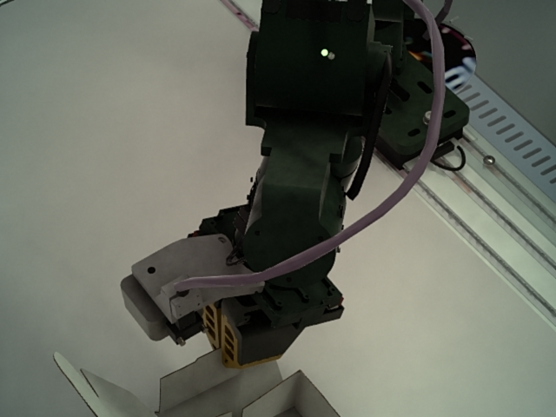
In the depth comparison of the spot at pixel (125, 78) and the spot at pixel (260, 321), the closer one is the spot at pixel (260, 321).
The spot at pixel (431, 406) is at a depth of 5 feet.
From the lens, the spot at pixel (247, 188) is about 5 feet away.
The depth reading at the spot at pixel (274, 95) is 4 feet.
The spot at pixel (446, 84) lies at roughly 6 feet from the camera.
